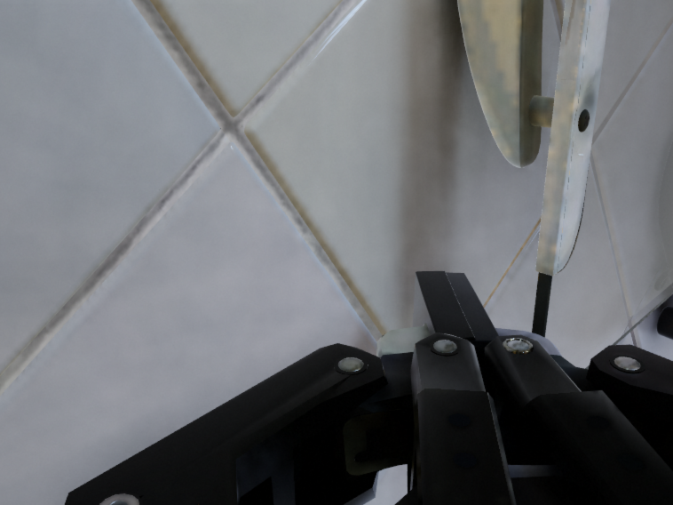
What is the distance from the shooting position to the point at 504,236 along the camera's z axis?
219 millimetres

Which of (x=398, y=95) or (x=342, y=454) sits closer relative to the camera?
(x=342, y=454)

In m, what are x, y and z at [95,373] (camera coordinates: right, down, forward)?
(-0.044, 0.022, 0.126)

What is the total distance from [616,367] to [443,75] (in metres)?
0.089

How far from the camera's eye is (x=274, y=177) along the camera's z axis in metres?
0.147

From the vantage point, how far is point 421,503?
85mm

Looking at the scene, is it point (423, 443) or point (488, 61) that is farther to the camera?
point (488, 61)

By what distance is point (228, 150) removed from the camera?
136 mm

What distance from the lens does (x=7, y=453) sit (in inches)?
4.64

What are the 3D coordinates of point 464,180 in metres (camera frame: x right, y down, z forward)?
(0.036, -0.020, 0.195)

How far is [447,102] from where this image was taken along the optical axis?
18.1 centimetres

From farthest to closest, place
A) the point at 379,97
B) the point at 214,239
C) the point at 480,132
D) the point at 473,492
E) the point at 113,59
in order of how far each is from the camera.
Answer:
the point at 480,132 → the point at 379,97 → the point at 214,239 → the point at 113,59 → the point at 473,492

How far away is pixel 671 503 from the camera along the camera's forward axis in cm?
8.2

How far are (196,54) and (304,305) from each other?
63 mm

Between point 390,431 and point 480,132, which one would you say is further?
point 480,132

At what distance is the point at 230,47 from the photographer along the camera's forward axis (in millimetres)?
130

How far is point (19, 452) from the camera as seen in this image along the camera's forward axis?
0.119 meters

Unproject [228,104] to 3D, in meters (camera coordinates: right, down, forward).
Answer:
(-0.021, -0.028, 0.133)

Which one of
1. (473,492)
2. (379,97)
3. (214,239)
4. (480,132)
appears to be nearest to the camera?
(473,492)

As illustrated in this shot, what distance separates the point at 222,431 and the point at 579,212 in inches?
4.20

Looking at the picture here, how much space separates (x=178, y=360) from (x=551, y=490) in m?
0.076

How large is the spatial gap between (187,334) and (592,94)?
10.4cm

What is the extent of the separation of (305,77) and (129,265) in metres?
0.053
